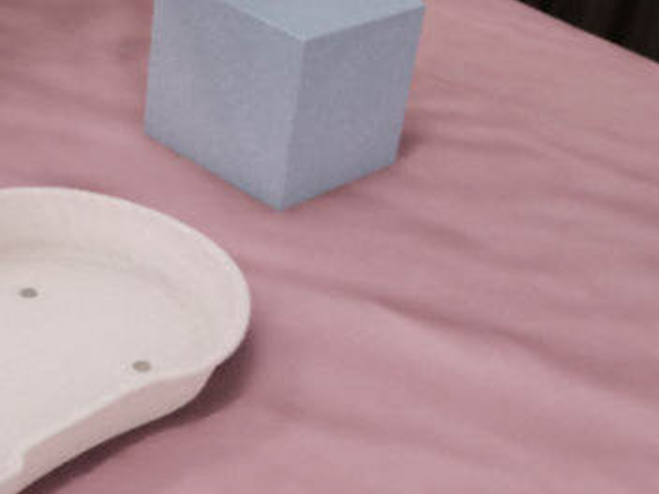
**What depth would a depth sensor at the camera report for the spot at (465, 405) in inches? Round it. Format: JSON**
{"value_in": 16}

**Of the light blue cube seen at (231, 68) and the spot at (611, 418), which one is farther from the camera? Format: JSON**
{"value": "light blue cube seen at (231, 68)"}

**Determine whether the spot at (613, 420) or the spot at (601, 169) is closer to the camera. Format: JSON**
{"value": "spot at (613, 420)"}

**depth check: the spot at (124, 145) beyond the white oval dish seen at (83, 304)? Format: JSON**
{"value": true}

